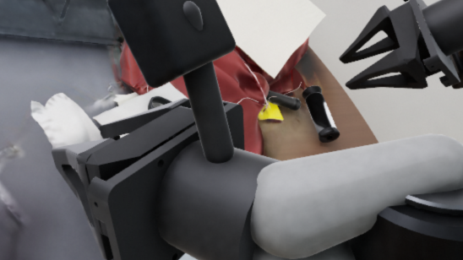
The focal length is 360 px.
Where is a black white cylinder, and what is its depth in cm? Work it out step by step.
Position in the image: (318, 110)
Endpoints: (308, 87), (331, 141)
Apparent size = sqrt((331 - 308)^2 + (141 - 87)^2) = 59 px
Physical size ≈ 8.6 cm
Depth = focal length * physical size / apparent size = 360 * 8.6 / 59 = 52.5 cm
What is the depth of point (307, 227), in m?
0.131
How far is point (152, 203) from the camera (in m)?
0.164
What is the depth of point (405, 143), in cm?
13.4
